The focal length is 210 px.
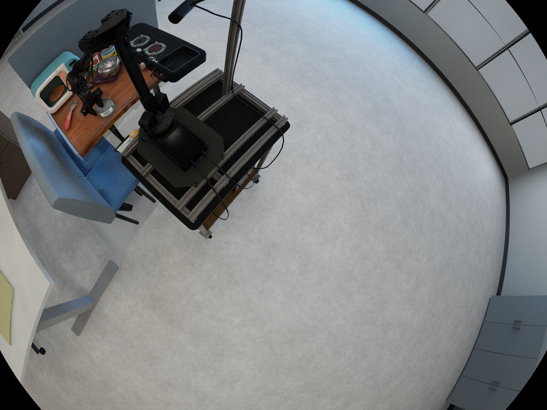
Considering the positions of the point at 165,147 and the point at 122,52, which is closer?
the point at 122,52

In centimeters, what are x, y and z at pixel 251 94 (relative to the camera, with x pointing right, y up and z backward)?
(-8.2, 41.2, -72.0)

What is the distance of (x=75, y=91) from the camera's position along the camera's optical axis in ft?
1.144

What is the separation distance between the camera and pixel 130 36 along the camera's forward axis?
0.552 meters

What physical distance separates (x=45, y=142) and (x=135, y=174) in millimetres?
473

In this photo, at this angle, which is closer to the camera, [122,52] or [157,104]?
[122,52]

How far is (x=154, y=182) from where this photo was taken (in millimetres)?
563

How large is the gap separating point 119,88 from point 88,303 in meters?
1.145

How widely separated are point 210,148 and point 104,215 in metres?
0.494

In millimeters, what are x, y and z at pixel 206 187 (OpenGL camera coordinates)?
(-201, 52, -614)

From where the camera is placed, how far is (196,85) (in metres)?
0.637

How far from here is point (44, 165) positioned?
0.365 metres

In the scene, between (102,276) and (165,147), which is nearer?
(165,147)

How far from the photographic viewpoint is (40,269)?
0.349 m

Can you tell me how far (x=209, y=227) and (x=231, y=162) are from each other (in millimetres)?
505

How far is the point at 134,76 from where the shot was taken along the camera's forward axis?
0.314 meters

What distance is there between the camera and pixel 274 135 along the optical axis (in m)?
0.707
